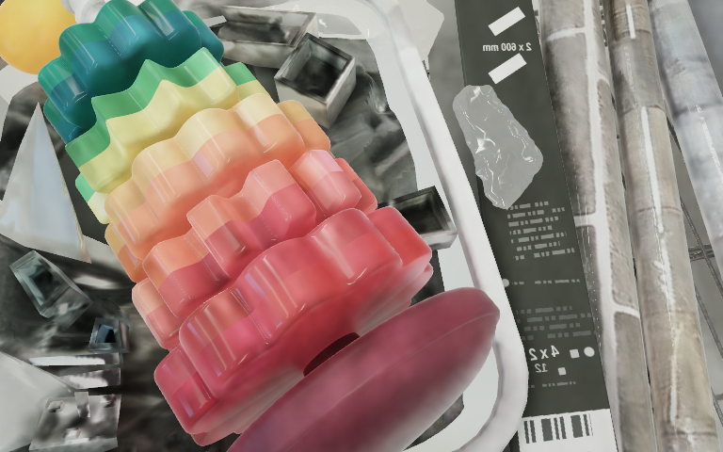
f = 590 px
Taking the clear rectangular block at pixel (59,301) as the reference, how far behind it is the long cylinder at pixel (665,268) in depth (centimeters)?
9.5 cm.

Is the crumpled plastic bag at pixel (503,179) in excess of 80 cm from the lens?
No.

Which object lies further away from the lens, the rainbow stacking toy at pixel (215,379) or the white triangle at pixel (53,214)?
The white triangle.

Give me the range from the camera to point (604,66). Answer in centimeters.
48.7 cm.

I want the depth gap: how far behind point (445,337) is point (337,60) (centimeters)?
16.3 cm.

